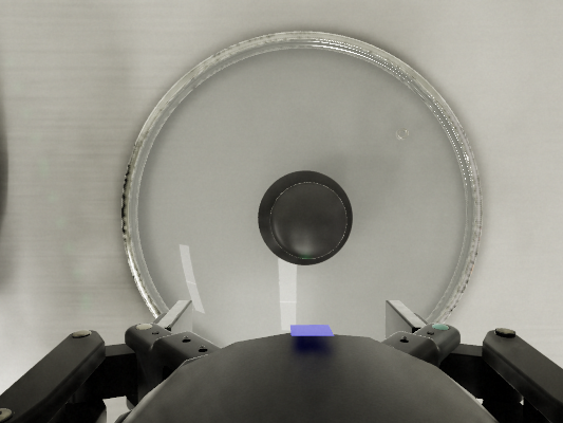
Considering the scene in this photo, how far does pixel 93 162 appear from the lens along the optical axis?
276 mm

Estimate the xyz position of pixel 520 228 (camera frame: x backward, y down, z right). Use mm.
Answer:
(-284, 12, 168)

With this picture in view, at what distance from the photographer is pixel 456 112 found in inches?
11.00

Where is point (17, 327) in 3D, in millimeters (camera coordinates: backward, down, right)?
(-281, 81, -186)

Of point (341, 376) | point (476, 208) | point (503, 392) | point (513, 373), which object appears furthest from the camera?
point (476, 208)

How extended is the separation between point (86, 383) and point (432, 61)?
0.274 m

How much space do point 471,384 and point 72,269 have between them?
0.842 ft

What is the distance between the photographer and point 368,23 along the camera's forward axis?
27.5 centimetres

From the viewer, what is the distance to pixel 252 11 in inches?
10.77

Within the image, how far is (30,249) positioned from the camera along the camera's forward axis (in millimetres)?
279

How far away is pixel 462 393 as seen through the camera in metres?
0.058

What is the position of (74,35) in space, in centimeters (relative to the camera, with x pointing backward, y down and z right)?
(-27.2, -12.0, -14.1)

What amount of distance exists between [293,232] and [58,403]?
0.478 feet

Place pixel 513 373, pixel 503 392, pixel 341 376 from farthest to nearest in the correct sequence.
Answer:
pixel 503 392 → pixel 513 373 → pixel 341 376

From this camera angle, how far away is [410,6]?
0.275 m

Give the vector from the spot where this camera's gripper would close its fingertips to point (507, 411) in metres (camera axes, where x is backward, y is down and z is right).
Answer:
(0.072, 0.011, 0.065)

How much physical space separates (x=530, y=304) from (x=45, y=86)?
37.0cm

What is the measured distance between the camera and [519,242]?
285 mm

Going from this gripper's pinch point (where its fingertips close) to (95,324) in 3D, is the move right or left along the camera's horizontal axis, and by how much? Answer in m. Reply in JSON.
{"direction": "left", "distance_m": 0.134}

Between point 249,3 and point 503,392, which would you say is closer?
point 503,392

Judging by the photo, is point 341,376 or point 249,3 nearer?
point 341,376

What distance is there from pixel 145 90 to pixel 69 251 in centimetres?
12.3

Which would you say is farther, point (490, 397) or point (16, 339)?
point (16, 339)

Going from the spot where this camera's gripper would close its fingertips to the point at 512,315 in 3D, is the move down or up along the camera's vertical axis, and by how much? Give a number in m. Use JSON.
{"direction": "down", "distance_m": 0.025}

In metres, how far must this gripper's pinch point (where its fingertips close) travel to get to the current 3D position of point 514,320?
0.190

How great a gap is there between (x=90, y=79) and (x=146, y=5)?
63 mm

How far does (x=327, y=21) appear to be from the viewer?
27.5 cm
